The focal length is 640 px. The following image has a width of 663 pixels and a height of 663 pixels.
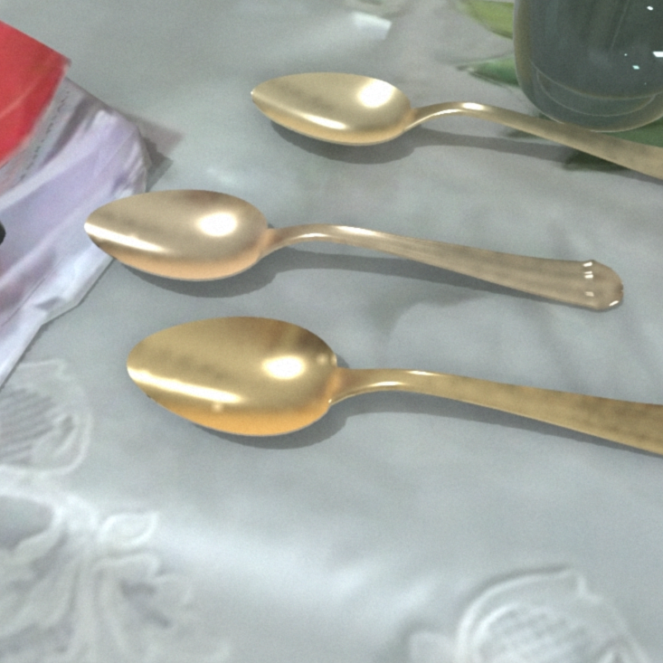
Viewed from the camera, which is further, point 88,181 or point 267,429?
point 88,181

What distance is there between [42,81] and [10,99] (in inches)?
0.41

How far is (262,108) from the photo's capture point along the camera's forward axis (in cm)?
22.0

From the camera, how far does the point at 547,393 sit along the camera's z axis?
0.156 metres

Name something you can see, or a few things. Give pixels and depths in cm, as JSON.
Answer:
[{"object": "rose gold spoon", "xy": [172, 246], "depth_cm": 19.8}]

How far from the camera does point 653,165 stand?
0.676ft

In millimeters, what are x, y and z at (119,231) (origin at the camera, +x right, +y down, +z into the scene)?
(-64, -30, 196)

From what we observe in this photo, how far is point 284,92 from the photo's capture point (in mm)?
228

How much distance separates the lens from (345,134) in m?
0.224

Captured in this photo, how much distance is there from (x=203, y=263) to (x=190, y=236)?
12 mm

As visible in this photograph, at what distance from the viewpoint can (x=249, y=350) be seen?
6.84 inches

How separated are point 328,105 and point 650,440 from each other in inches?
5.99

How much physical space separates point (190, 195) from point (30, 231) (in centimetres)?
4.7

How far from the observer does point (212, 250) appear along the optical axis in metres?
0.198

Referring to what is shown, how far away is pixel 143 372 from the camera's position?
0.543 ft

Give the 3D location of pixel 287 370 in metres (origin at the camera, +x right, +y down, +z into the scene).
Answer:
(-0.012, 0.011, 0.172)

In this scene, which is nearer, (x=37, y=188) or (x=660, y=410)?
(x=660, y=410)
